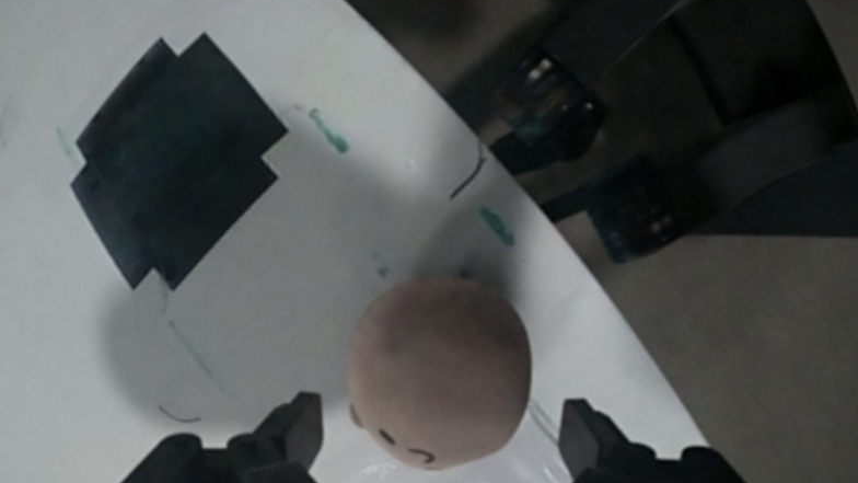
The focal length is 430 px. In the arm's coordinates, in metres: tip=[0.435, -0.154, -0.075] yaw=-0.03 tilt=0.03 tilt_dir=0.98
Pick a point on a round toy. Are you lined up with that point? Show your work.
Round toy: at (468, 361)
Spot straight below the gripper: (441, 404)
Offset right in the picture ≈ 0.011 m
Offset up in the picture ≈ 0.016 m
Picture right, in the arm's axes = (cos(yaw), sin(yaw)) = (cos(-0.03), sin(-0.03)) = (1.000, -0.030)
Picture up, in the arm's axes = (-sin(yaw), cos(yaw)) = (0.030, 1.000)
Move = offset right × picture right + offset up × picture up = 0.011 × (1.000, -0.030) + 0.016 × (0.030, 1.000) = (0.011, 0.016) m
Target = tip + move = (0.435, -0.154) + (0.011, 0.016) = (0.446, -0.138) m
Distance to move = √(0.011² + 0.016²) = 0.019 m
Lined up (within 0.02 m)? 0.019 < 0.02, so yes
